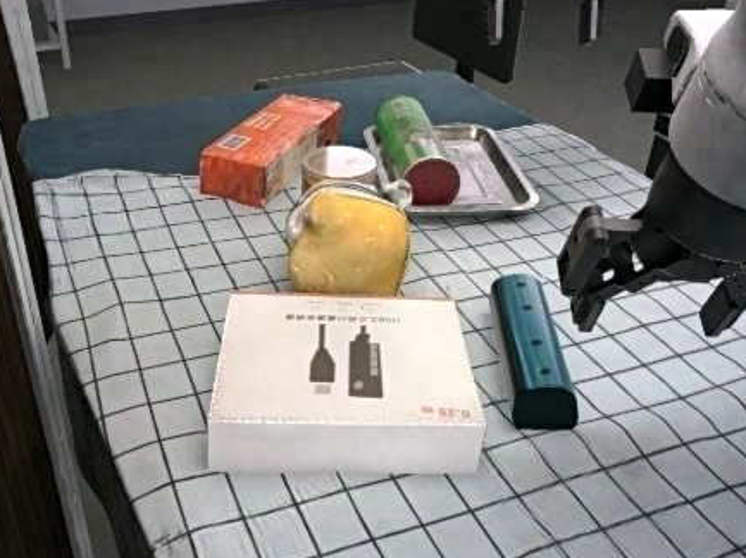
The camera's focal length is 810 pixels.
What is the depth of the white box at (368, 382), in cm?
61.4
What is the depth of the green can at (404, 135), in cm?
99.7
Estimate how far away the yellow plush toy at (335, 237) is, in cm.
72.6
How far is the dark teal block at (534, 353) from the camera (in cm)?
66.9
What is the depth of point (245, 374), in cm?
61.3
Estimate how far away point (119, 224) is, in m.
0.89
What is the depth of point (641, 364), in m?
0.71
